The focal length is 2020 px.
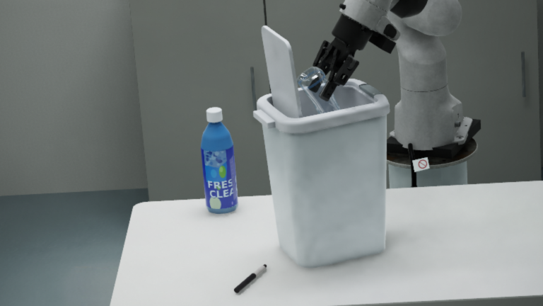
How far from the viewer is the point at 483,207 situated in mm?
4410

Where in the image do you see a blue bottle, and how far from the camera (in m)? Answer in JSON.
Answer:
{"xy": [225, 173], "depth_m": 4.445}

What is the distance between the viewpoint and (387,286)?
13.363ft

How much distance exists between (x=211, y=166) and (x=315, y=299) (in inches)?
20.61

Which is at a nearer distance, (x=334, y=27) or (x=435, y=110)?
(x=334, y=27)

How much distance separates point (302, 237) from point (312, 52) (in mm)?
1907

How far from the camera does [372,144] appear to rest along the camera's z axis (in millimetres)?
4127

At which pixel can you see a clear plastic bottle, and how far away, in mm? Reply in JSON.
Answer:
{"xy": [313, 81], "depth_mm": 4101}

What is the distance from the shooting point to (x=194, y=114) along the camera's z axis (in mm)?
6083

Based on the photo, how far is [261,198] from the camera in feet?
14.920

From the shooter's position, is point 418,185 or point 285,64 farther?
point 418,185

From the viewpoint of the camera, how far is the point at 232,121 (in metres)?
6.088

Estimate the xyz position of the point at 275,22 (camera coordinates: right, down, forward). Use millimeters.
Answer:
(11, -385, 5970)

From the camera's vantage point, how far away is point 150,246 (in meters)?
4.345

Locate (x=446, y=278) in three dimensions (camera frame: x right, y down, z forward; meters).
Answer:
(0.353, 0.253, 4.087)

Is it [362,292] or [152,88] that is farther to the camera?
[152,88]

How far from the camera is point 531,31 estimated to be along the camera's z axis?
595.6 cm

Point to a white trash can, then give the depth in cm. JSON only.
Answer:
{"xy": [346, 146], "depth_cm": 410.6}

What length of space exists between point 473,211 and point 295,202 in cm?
47.5

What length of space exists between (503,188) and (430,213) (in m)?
0.205
